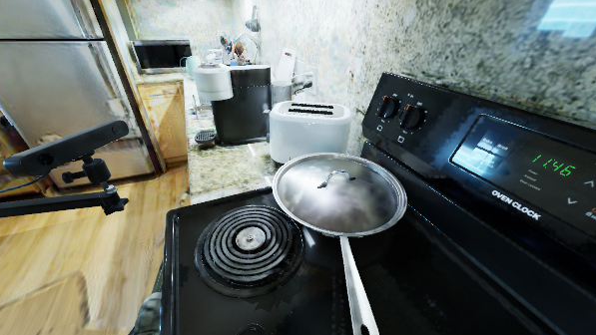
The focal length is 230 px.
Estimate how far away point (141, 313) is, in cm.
42.8
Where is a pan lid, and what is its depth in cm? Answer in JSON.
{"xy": [353, 193], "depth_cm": 52.3}
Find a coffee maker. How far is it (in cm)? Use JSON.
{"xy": [247, 106], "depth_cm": 89.8}
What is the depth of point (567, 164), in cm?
30.4
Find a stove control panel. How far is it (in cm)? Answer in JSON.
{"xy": [539, 186], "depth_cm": 32.7}
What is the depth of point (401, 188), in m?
0.545
